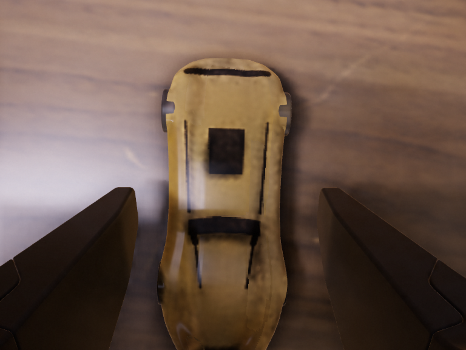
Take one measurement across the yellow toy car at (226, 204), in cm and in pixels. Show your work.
Actual size ~ 2.7 cm
Endpoints: (168, 203), (279, 205)
Size in pixels = sqrt((279 - 168)**2 + (205 - 203)**2) = 111 px
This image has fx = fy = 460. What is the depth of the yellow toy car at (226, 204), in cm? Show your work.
Depth = focal length * actual size / size in pixels = 460 * 2.7 / 111 = 11.2 cm
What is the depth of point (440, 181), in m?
0.12
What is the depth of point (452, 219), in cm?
12.5
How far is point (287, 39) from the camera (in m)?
0.12
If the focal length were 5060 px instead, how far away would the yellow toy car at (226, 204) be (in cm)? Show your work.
Depth = focal length * actual size / size in pixels = 5060 * 2.7 / 111 = 123.1 cm
